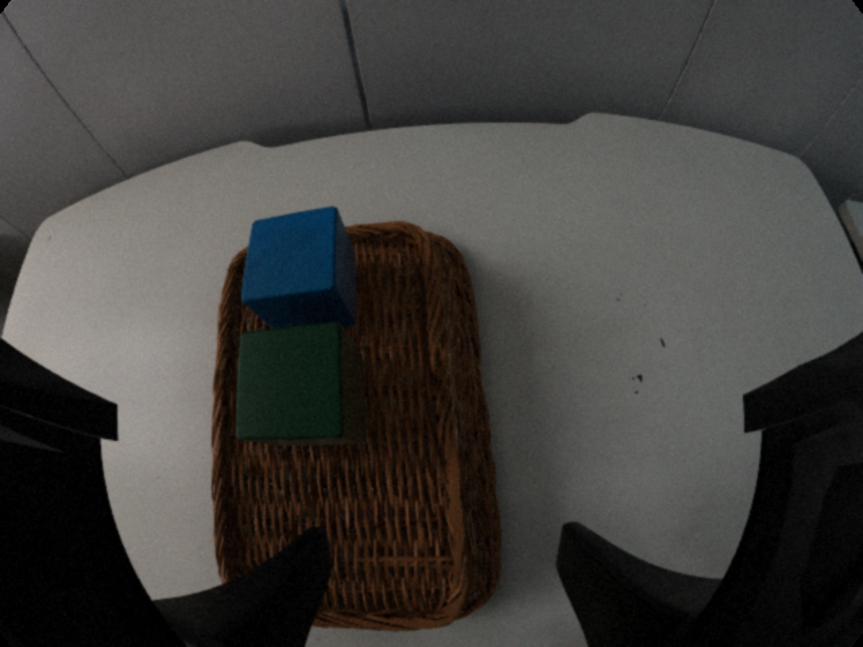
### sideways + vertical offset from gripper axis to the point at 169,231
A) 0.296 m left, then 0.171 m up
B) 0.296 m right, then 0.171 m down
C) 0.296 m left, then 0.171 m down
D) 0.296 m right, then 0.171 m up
A)

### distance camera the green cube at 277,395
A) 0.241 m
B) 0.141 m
B)

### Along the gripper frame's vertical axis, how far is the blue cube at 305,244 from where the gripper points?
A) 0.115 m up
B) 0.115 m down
A)

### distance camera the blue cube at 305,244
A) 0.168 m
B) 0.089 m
A)

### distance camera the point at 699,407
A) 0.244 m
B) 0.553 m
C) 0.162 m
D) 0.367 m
A)

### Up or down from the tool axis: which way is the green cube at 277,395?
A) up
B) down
A)

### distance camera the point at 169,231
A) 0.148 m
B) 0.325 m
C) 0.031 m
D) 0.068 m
B)

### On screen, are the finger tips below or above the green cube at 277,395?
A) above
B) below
B)

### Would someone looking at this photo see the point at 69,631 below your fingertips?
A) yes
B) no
A)

